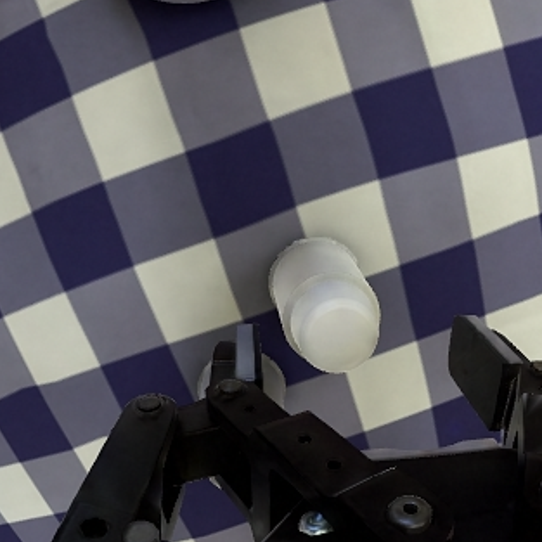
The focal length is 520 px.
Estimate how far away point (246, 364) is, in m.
0.132
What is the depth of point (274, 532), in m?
0.078
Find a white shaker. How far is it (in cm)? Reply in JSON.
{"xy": [328, 293], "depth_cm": 18.5}
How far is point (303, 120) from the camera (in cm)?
22.4
